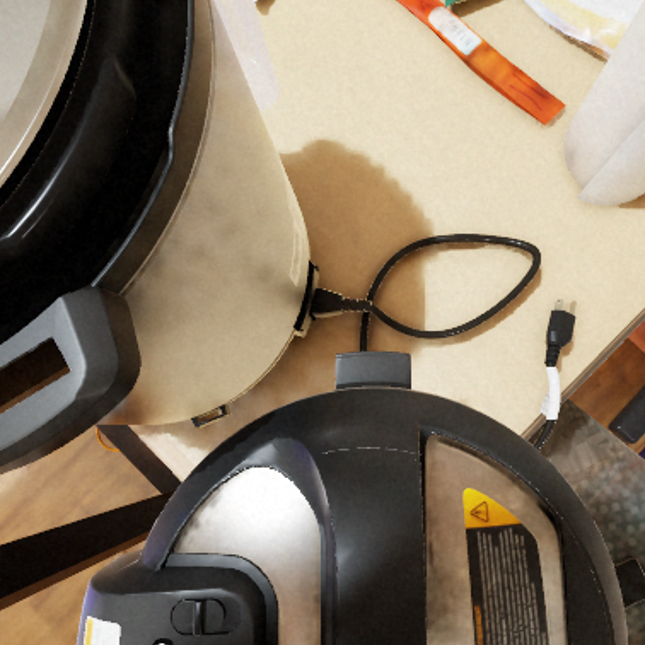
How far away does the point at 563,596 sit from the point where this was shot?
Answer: about 119 millimeters
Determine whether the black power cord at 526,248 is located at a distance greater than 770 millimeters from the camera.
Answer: no
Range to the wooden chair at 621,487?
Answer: about 463 millimeters
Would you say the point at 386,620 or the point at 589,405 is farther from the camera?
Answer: the point at 589,405
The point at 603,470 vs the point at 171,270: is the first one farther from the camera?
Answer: yes
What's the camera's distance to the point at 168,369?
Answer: about 203 millimeters
